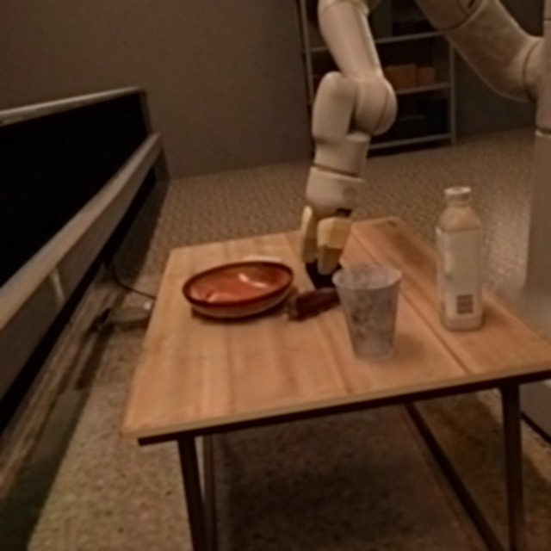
- camera range to the spot at pixel (46,292) (feet): 4.9
- camera range to the orange bowl near (240,297) (feet): 3.6
- camera range to the cup near (372,306) (feet): 2.5
- camera range to the spot at pixel (257,459) (feet): 4.5
- camera range to the white bottle near (459,274) (feet): 2.7
